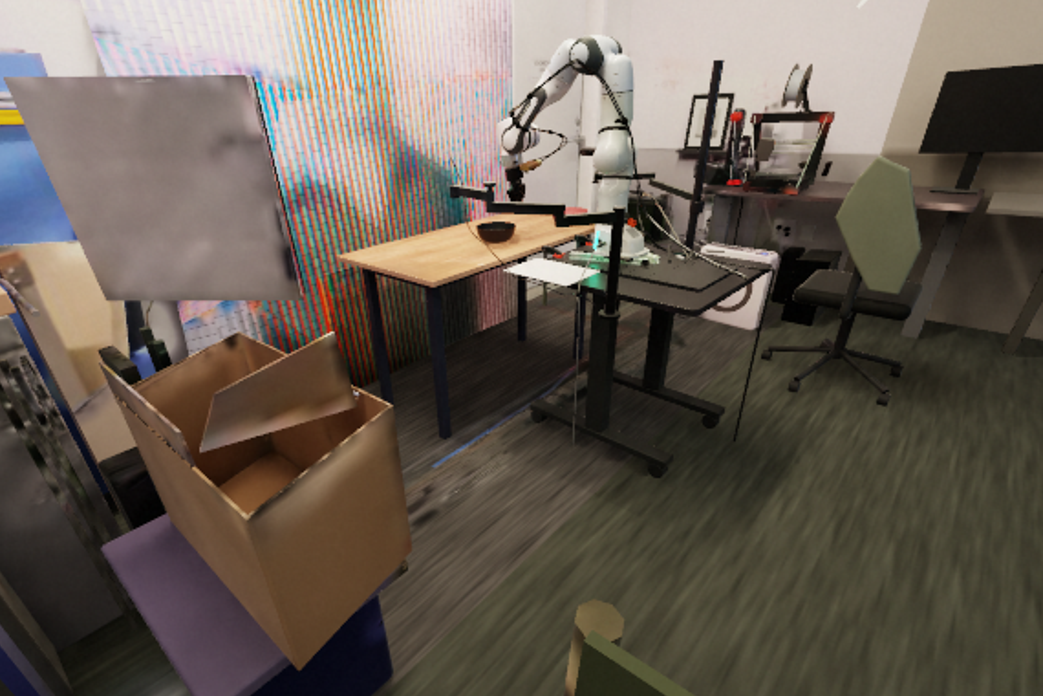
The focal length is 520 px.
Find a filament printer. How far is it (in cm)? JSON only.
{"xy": [752, 180], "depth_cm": 297.3}
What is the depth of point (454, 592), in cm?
154.4
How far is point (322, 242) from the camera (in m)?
2.307
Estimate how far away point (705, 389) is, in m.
2.530
